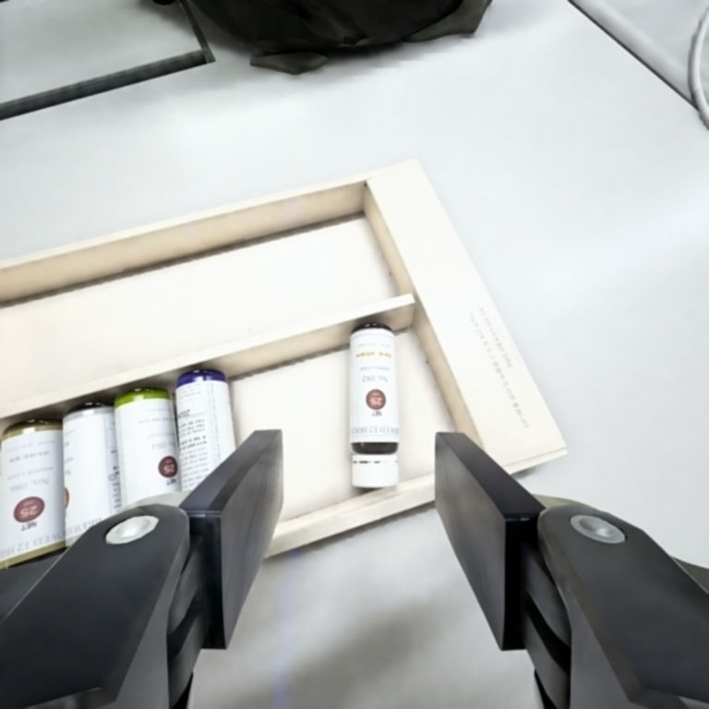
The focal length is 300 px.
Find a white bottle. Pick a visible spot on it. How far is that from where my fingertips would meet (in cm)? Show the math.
Where the fingertips would meet: at (360, 465), depth ≈ 8.3 cm
White bottle: at (367, 394), depth ≈ 14.3 cm
Ahead = object depth − fingertip depth = 14.3 − 8.3 = 6.0 cm
Right of the fingertips ≈ 0.5 cm
Down from the fingertips ≈ -1.1 cm
Straight-line distance = √(ahead² + right² + down²) = √(6.0² + 0.5² + (-1.1)²) = 6.1 cm
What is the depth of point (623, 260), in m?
0.199
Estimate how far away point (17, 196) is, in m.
0.216
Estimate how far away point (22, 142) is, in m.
0.232
